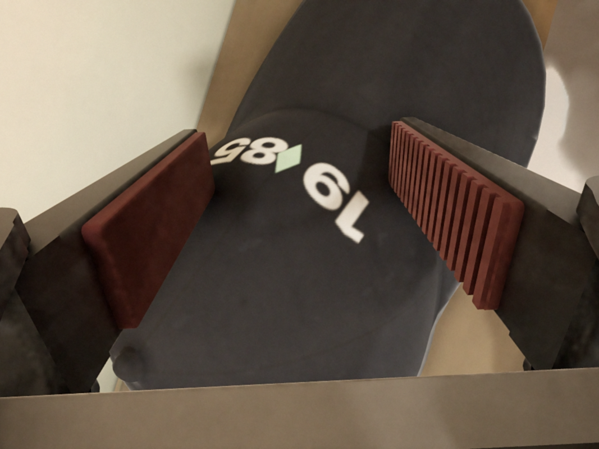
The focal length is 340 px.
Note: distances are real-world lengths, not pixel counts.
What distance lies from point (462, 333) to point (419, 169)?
105mm

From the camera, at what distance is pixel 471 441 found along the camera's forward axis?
0.067 ft

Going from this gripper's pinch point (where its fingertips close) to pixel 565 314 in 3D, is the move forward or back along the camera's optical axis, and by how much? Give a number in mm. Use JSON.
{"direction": "back", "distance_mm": 77}

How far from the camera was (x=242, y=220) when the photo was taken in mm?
111

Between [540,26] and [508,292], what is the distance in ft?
0.493

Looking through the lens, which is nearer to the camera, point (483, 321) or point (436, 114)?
point (436, 114)

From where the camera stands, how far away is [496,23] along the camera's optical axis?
12.8 centimetres

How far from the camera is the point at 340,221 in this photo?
0.362 ft

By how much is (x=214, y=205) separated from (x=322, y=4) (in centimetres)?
10.8

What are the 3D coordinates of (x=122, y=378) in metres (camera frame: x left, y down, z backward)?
(0.054, 0.047, -0.105)

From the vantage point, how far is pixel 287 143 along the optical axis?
125 mm

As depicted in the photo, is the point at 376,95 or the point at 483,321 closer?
the point at 376,95

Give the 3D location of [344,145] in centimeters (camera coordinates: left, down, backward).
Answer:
(-1.7, -2.9, -12.4)

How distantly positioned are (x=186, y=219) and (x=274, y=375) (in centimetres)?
5.2

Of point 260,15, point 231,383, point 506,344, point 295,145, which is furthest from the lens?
point 260,15

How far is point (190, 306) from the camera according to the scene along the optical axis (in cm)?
10.6

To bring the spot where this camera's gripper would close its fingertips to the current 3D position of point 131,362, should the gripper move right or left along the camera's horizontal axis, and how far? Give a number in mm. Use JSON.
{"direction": "left", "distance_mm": 52}

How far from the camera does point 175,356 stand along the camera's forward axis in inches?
4.09

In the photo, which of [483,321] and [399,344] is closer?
[399,344]

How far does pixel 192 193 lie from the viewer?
9.8cm

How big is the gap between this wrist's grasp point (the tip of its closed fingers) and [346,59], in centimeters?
4.9

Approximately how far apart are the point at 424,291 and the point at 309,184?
0.057m

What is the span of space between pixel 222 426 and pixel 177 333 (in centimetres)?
9.1

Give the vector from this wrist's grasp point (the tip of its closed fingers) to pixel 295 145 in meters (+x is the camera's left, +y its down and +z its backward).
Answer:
(0.002, -0.004, -0.002)

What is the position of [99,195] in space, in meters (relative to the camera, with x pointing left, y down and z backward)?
(0.036, -0.005, -0.062)

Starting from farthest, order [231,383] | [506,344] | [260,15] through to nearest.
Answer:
1. [260,15]
2. [506,344]
3. [231,383]

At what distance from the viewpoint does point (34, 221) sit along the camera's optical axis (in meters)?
0.053
